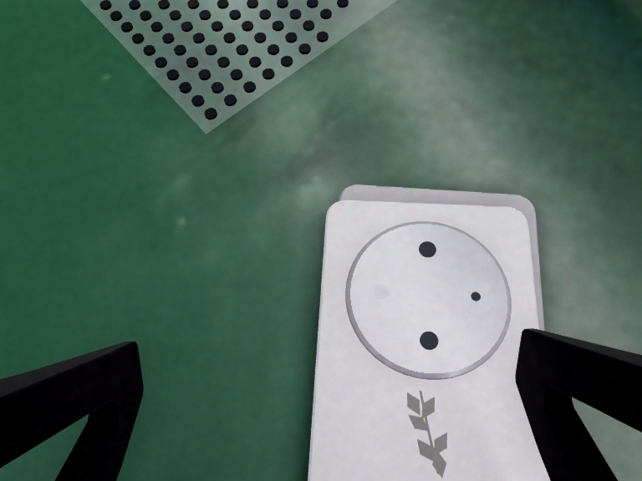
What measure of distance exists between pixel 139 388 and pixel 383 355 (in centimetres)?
7.6

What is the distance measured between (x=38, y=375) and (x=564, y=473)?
0.315ft

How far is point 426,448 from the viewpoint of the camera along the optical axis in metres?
0.151

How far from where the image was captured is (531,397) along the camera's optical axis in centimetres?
11.0

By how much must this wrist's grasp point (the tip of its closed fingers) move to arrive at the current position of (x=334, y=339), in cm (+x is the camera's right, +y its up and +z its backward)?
(0.3, -0.4, -4.6)

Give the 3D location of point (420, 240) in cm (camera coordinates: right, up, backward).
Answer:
(3.5, 0.0, -17.5)

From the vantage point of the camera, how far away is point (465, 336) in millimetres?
162

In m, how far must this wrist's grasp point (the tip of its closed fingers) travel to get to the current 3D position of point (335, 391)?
0.044

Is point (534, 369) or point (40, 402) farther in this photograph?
point (534, 369)

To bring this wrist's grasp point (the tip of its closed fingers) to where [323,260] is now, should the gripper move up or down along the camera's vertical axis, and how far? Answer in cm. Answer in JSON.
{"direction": "up", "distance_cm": 2.1}

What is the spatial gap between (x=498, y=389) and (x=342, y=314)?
5.4 cm

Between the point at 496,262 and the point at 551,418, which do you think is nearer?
the point at 551,418

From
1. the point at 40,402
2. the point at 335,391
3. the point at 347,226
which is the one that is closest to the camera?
the point at 40,402

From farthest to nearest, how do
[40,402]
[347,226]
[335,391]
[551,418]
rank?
[347,226] → [335,391] → [551,418] → [40,402]

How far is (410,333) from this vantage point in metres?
0.163

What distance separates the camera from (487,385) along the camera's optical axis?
15.7cm

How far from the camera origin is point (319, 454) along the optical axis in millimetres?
151

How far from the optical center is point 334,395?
158 millimetres

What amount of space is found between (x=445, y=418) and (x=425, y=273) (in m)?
0.046

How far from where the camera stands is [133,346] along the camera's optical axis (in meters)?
0.113

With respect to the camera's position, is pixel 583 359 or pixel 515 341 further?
pixel 515 341

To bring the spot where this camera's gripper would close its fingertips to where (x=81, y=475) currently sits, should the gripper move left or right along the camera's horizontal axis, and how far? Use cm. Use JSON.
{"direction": "left", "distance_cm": 4.7}

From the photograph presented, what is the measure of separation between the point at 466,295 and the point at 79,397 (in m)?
0.120

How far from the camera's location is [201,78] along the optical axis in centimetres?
21.2

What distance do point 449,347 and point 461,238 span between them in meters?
0.039

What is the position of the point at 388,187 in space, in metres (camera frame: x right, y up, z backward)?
(0.025, 0.020, -0.189)

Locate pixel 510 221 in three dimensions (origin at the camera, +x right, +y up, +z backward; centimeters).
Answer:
(6.7, 0.7, -17.8)
